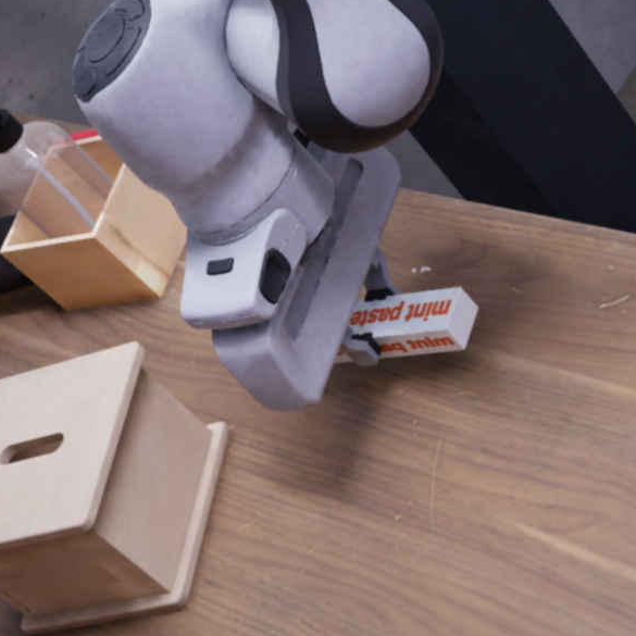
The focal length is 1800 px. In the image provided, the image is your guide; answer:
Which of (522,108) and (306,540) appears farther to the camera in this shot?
(522,108)

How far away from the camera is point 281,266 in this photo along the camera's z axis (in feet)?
3.603

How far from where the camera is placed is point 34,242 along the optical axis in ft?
4.766

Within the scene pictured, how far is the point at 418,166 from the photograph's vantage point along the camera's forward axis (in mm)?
2476

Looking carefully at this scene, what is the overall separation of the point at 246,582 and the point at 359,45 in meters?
0.396

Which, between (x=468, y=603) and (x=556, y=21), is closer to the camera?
(x=468, y=603)

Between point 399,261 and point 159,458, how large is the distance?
228 millimetres

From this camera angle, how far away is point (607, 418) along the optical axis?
110.0 cm

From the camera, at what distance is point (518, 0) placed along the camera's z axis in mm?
1752

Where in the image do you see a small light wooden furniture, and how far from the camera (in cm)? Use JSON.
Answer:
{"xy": [122, 475], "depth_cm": 120.6}

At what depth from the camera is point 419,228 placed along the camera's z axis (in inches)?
51.88

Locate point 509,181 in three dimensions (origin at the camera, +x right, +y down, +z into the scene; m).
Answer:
(0.196, -0.140, 1.840)

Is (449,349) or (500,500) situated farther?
(449,349)

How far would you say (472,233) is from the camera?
1280 mm

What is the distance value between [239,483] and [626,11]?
1.612 metres

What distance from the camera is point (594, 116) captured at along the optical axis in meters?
1.850

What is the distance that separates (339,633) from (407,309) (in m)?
0.220

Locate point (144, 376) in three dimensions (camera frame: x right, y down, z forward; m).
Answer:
(-0.121, 0.041, 1.248)
